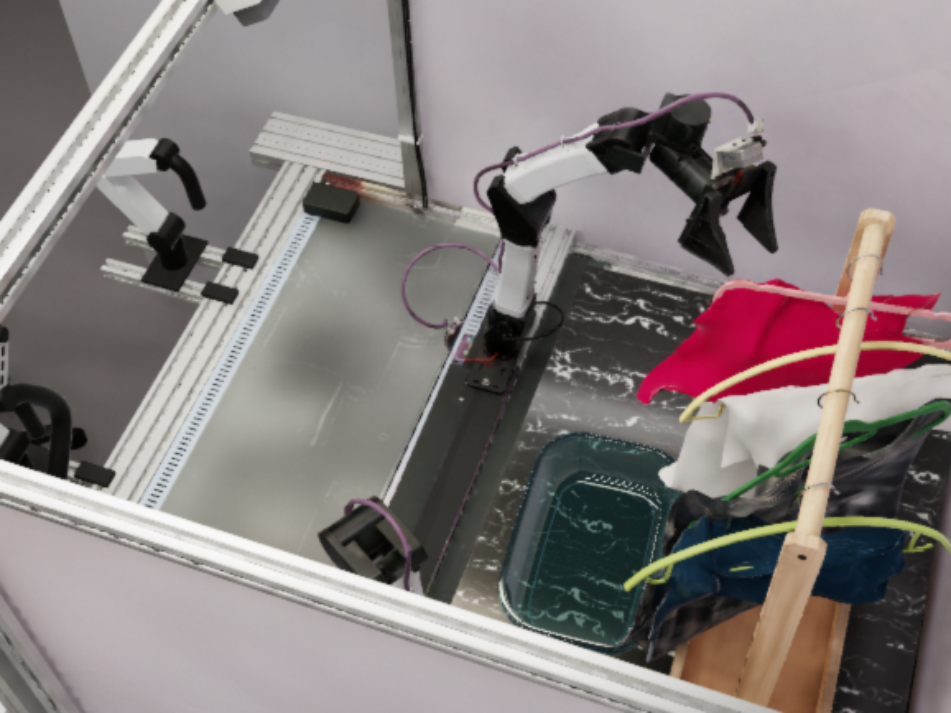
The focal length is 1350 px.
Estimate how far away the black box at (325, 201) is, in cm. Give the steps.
Real size ≈ 10.7 cm
Edges: (304, 196), (356, 209)
Apparent size = sqrt((356 - 304)^2 + (209 - 196)^2) = 54 px
Depth = focal length * real size / apparent size = 1350 * 10.7 / 54 = 267.5 cm
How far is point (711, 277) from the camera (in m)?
2.53
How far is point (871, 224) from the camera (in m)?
1.81
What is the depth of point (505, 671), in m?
1.09
